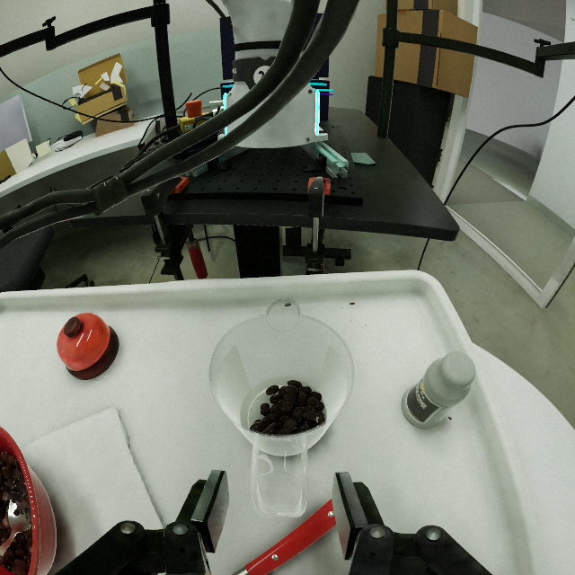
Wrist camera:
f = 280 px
Input: What's the distance to the red handled utensil near (288, 544) from the camera position, in millimeters? Just the number.
Output: 131
Input: Is the small grey bottle near (427, 397) at a distance of less than 60 mm from the tips of the gripper fingers? True or false?
Output: False.
Input: The dark beans near (280, 411): how far in front of the fingers, along the direction the hand points, in millimeters? Just the number.
Output: 90
Input: Is the gripper's aim off the point at (305, 553) by no more than 40 mm? True or false?
Output: False.
